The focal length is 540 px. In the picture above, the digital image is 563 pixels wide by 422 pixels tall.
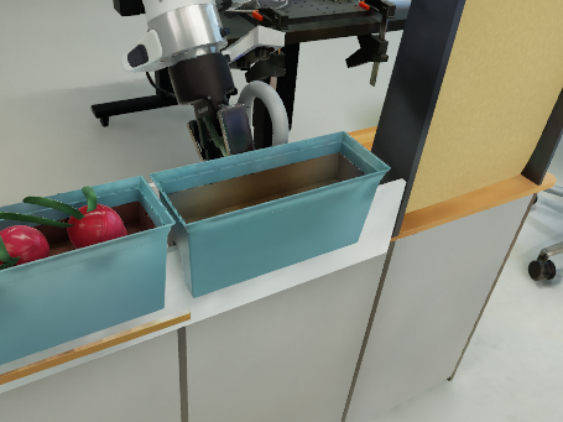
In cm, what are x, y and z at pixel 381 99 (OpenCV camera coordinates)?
(47.0, -52.1, 254.7)

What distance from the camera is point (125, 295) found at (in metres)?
0.547

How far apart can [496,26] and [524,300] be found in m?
1.064

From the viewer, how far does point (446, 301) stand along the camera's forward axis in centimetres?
103.5

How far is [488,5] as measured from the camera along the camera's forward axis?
0.678 m

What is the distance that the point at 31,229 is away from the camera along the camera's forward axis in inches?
19.79

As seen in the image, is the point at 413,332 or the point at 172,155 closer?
the point at 413,332

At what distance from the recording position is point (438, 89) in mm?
667

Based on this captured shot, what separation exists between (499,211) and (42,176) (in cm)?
146.9

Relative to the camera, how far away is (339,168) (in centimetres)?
71.1

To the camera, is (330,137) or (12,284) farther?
(330,137)

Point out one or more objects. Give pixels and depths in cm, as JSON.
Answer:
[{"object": "red radish", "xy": [30, 241], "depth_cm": 49.0}, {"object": "planter box", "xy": [314, 192], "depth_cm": 59.4}, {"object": "grey tap", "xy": [261, 87], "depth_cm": 67.1}]

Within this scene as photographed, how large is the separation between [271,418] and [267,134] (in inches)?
29.70

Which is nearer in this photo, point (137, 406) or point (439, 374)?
point (137, 406)

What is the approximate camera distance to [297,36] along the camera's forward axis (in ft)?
3.583

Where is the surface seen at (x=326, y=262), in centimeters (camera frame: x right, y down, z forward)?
(6.2, 7.2, 75.6)

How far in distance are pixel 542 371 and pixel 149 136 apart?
153.3 cm

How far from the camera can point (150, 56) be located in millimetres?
660
